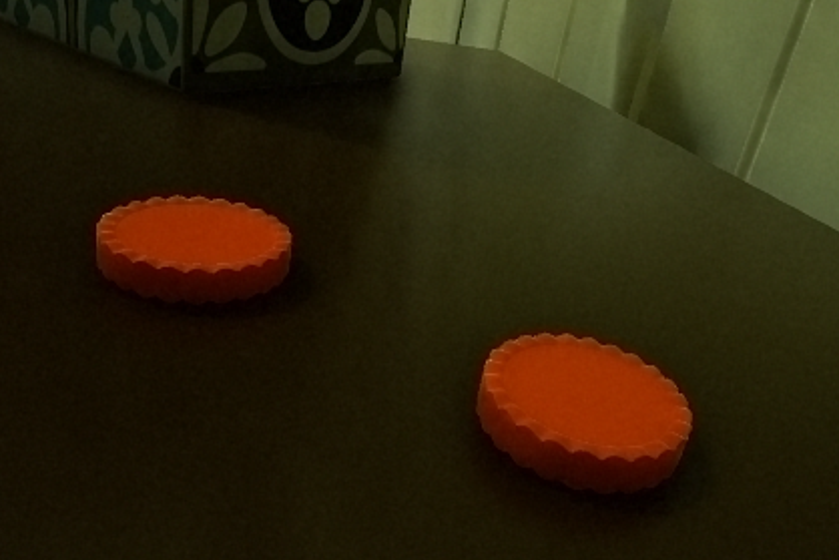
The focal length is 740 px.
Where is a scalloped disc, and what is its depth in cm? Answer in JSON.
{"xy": [599, 410], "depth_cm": 10.8}
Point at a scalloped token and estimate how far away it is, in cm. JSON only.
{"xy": [191, 269], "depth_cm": 11.9}
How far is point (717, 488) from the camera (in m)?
0.108
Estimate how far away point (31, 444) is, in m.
0.088
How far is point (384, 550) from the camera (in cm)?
8.5
